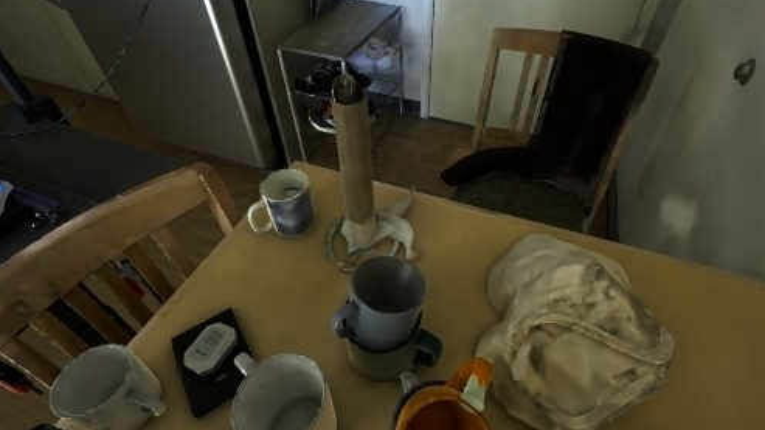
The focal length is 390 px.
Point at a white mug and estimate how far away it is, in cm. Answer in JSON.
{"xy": [118, 379], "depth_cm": 48.9}
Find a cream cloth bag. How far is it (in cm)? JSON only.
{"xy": [570, 360], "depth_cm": 45.0}
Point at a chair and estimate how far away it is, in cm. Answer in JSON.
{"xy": [17, 294], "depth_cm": 49.0}
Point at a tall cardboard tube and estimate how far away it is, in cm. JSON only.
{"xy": [356, 134], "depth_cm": 49.2}
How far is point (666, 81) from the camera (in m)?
1.480
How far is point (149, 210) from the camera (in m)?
0.606
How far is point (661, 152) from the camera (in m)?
1.336
